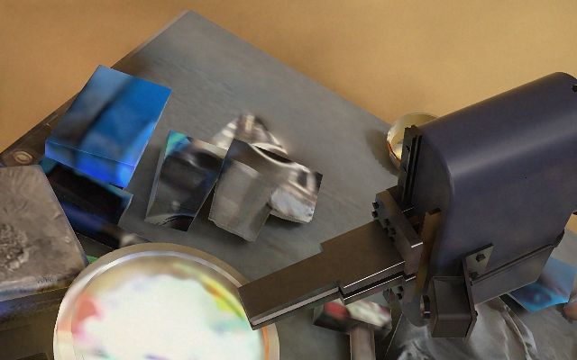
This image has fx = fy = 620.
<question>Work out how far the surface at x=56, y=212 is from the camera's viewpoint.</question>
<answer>About 34.2 cm.</answer>
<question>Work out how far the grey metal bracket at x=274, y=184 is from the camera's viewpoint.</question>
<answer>About 54.7 cm.</answer>
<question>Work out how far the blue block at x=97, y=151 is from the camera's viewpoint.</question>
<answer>About 45.4 cm.</answer>
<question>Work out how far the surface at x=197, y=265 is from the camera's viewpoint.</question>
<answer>About 34.3 cm.</answer>
